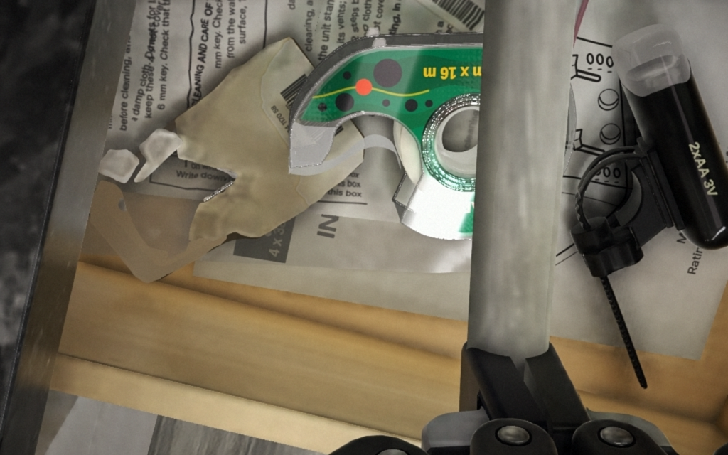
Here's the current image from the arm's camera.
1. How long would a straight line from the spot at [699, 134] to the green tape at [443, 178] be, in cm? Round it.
9
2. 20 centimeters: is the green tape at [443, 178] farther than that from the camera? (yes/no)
Yes
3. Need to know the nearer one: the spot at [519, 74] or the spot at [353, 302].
spot at [519, 74]
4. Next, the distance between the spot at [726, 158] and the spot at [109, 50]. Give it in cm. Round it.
25
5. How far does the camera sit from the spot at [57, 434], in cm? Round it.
30
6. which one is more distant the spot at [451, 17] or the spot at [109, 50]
spot at [451, 17]
